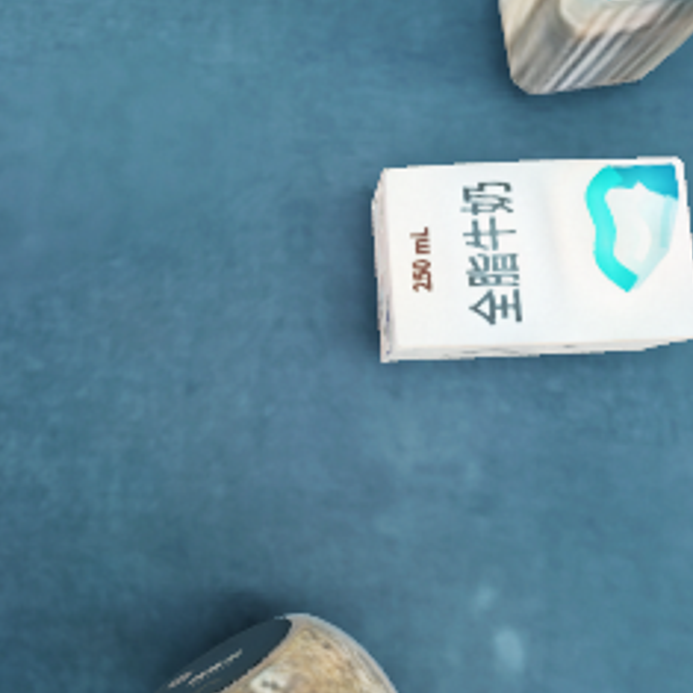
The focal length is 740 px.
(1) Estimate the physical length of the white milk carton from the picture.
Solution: ~0.107 m
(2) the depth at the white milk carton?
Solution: ~0.251 m
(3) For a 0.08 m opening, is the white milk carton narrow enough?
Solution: yep
